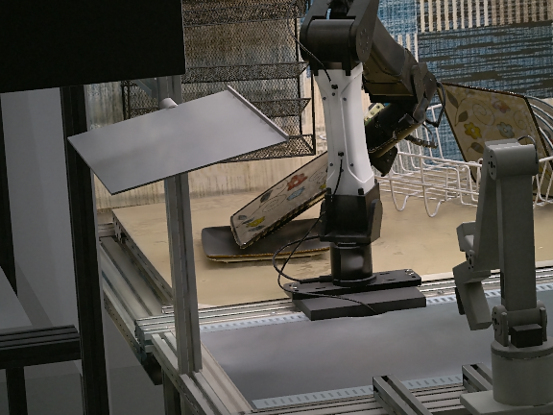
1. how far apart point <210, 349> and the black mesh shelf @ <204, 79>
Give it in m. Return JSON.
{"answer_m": 0.96}
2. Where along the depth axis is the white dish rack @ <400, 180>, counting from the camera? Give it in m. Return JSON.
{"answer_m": 4.58}
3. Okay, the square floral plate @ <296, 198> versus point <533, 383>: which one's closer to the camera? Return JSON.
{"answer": "point <533, 383>"}
